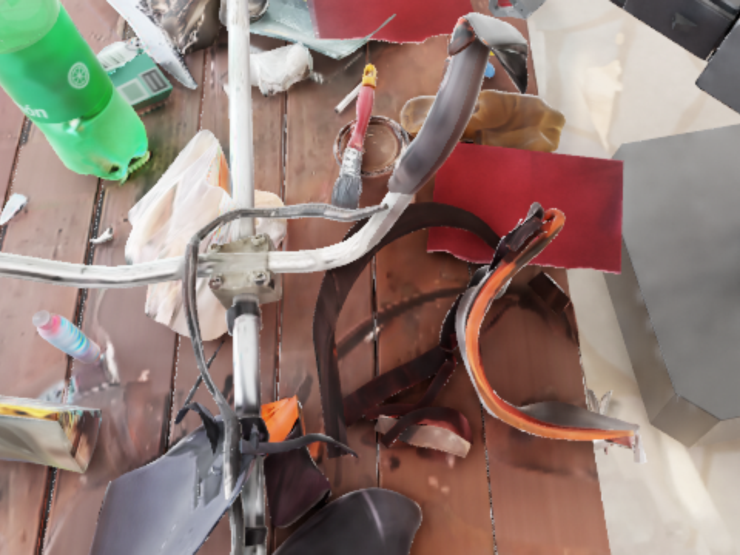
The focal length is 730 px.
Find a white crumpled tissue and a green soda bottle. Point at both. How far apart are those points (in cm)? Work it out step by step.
White crumpled tissue: pixel (272, 76), depth ≈ 91.9 cm
Green soda bottle: pixel (25, 42), depth ≈ 68.4 cm
Difference across the image ≈ 17.6 cm
Depth difference = 91.9 - 68.4 = 23.5 cm
Straight-line distance = √(difference across the image² + depth difference²) = √(17.6² + 23.5²) = 29.4 cm
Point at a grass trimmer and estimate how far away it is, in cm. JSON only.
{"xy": [244, 265], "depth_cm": 69.4}
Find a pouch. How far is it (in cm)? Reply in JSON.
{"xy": [73, 435], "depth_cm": 68.6}
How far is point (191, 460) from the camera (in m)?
0.656
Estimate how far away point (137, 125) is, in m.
0.868
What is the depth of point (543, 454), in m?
0.737
